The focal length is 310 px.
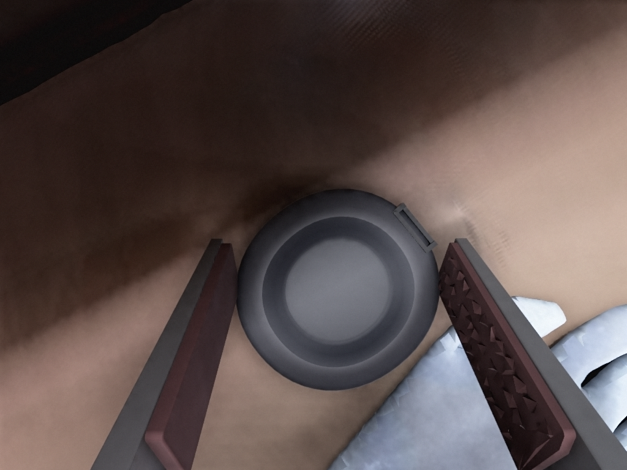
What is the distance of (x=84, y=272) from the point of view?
11.9cm

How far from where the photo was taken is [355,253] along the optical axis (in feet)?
0.33

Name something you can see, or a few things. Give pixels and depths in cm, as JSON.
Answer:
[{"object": "dark round container", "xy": [327, 259], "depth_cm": 10.1}]

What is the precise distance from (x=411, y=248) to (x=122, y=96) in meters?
0.12

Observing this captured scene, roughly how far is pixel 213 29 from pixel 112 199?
0.252 feet

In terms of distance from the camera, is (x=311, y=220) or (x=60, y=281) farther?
(x=60, y=281)

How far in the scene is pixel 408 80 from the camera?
0.12 metres

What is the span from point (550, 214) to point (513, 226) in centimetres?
1.4

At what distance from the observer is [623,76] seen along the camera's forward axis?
4.53 inches

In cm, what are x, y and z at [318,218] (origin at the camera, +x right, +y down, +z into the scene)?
(0.2, -0.5, 9.9)

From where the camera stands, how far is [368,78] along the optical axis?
0.12 metres

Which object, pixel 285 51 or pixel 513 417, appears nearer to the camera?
pixel 513 417

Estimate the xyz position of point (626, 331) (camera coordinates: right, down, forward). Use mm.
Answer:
(114, 35, 113)

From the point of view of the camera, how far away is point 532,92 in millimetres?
118

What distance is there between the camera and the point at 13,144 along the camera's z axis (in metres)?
0.12

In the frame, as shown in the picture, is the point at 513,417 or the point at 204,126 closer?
the point at 513,417

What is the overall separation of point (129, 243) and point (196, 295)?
6.2cm

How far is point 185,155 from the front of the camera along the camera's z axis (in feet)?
0.40
